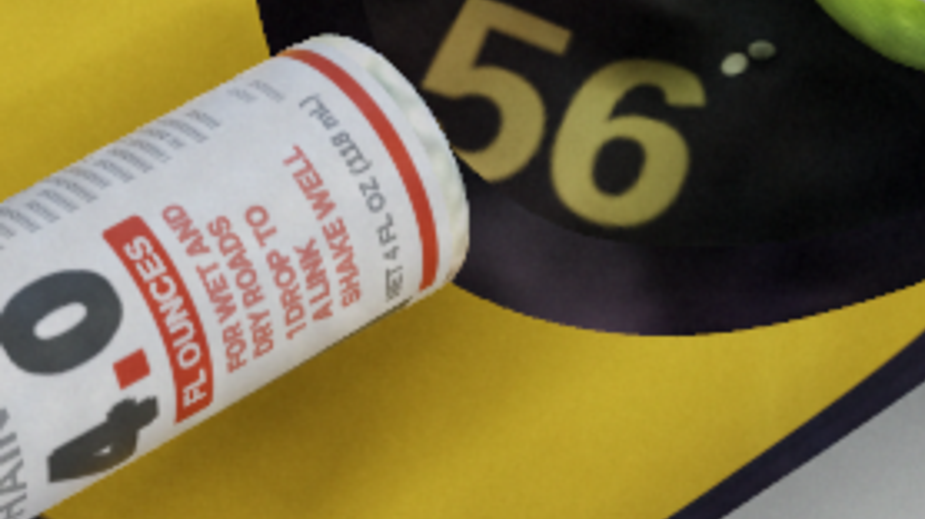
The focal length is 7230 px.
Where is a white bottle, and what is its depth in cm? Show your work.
Location: (128, 327)
Endpoints: (115, 143), (254, 392)
Span in the image = √((254 − 115)² + (392 − 143)²) = 285 px
Actual span ≈ 4.0 cm
Distance = focal length × actual span / span in the image = 7230 × 4.0 / 285 = 101.5 cm
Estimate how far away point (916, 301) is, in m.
1.039
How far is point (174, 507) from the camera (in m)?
1.025
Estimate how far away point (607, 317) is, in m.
1.052
